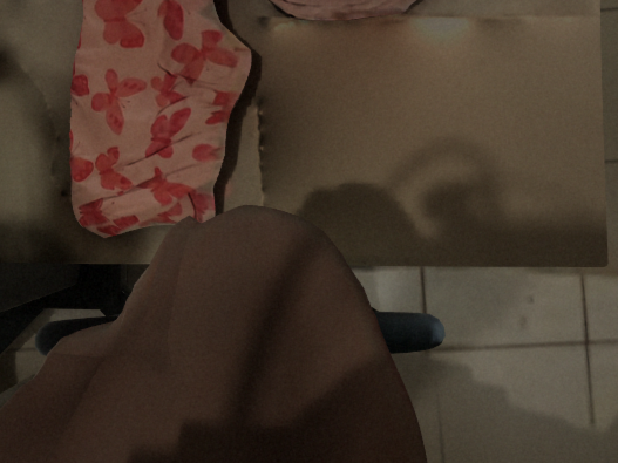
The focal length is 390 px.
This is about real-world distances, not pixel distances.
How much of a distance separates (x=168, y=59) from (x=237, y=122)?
97 millimetres

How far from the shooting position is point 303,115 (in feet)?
1.373

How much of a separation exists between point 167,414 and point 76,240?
35.6cm

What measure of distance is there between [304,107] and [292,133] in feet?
0.102

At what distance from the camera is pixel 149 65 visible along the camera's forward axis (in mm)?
356

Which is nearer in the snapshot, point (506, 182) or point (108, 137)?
point (108, 137)

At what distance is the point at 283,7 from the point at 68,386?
0.402 metres

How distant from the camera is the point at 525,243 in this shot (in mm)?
451

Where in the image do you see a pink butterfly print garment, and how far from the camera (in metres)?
(168, 68), 0.358 metres

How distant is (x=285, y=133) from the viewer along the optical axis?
1.370 ft

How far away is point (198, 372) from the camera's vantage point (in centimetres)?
12.5

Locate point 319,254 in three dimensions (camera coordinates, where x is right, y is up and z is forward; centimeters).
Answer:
(0.2, -0.7, 15.0)

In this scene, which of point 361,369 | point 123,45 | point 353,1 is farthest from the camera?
point 353,1

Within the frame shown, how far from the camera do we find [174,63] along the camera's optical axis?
0.358m

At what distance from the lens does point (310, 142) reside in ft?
1.381

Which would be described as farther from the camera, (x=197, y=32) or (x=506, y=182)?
(x=506, y=182)

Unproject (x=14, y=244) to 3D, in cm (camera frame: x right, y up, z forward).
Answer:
(-33.2, -1.3, 39.2)

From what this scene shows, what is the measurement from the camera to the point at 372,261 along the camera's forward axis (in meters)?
0.435
